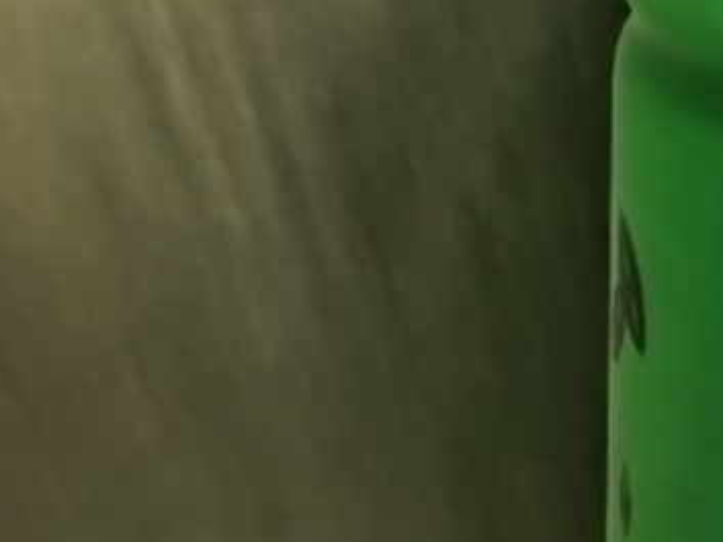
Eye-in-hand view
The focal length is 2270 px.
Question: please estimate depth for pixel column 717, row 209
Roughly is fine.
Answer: The depth is 5 inches.

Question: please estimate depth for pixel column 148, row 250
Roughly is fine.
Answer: The depth is 6 inches.

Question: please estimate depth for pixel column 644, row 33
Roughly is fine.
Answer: The depth is 5 inches.

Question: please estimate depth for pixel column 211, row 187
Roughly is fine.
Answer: The depth is 6 inches.

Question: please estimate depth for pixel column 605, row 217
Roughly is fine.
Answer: The depth is 7 inches.

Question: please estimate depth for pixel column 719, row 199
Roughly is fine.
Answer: The depth is 5 inches.

